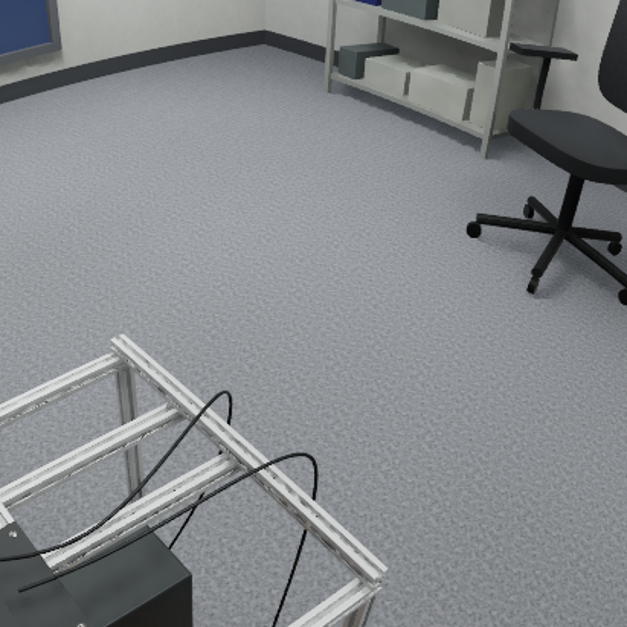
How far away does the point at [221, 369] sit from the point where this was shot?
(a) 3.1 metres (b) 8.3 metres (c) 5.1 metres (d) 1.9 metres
(d) 1.9 metres

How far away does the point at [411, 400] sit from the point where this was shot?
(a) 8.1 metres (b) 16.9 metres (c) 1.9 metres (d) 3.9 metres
(c) 1.9 metres

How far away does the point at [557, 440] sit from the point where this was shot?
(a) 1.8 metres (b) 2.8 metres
(a) 1.8 metres

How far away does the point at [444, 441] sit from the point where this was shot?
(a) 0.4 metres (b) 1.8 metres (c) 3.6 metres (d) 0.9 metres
(b) 1.8 metres

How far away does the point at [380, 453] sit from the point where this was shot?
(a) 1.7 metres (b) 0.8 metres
(a) 1.7 metres

